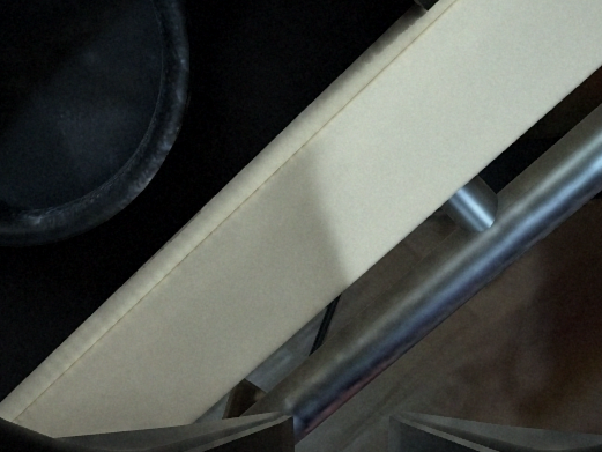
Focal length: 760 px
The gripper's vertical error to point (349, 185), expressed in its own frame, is 2.7 cm up.
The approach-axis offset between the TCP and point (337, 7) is 10.7 cm.
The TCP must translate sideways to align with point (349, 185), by 0.1 cm to the right.
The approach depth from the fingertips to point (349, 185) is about 1.7 cm.
